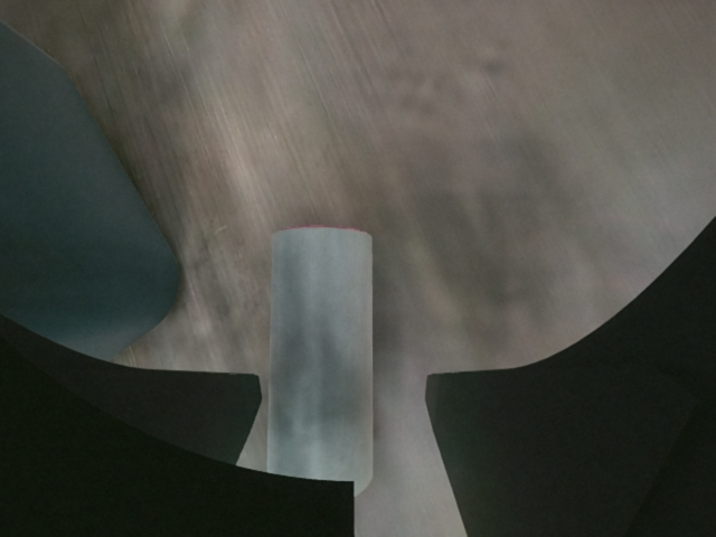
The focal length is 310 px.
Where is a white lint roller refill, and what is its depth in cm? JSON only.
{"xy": [338, 394], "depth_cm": 11.3}
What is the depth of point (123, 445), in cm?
1.4
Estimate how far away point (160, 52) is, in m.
0.185
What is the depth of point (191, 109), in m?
0.179
